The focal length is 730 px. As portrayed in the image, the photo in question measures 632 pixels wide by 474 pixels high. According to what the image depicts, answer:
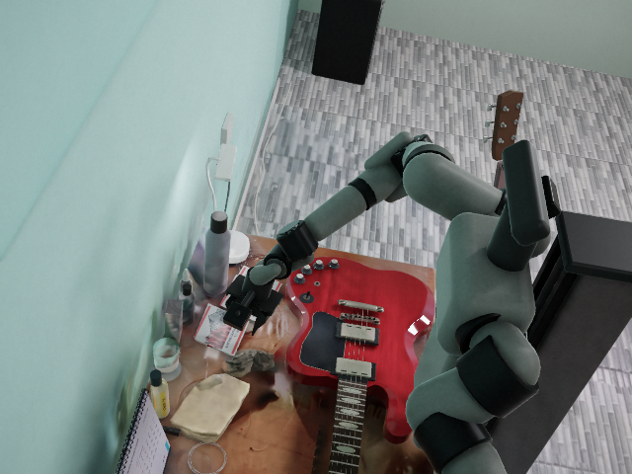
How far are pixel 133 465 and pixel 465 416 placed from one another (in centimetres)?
53.9

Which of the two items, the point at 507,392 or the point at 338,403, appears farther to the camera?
the point at 338,403

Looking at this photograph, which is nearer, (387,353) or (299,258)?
(299,258)

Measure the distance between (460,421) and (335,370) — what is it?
0.499 m

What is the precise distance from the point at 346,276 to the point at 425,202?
0.529m

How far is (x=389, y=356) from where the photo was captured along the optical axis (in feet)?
4.878

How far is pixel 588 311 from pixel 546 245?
0.165 meters

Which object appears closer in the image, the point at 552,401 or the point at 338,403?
the point at 552,401

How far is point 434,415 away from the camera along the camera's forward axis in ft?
3.173

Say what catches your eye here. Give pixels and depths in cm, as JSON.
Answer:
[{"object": "yellow bottle", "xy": [157, 396], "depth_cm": 132.8}, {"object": "red electric guitar", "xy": [353, 285], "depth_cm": 163.5}, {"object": "brown guitar", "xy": [513, 99], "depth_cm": 174.9}, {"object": "desk calendar", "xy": [148, 441], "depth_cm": 122.4}, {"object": "beige cloth", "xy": [197, 425], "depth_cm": 137.4}]

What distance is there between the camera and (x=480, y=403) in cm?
93.8

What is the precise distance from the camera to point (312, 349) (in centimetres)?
147.2

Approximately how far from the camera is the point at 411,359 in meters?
1.489

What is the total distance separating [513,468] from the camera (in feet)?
4.339

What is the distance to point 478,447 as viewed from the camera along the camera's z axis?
3.102ft

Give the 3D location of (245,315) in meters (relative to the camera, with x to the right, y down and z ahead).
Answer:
(-0.133, 0.148, 1.383)

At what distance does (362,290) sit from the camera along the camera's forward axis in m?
1.627

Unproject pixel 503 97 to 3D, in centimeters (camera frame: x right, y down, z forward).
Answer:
(44.1, -32.9, 173.0)
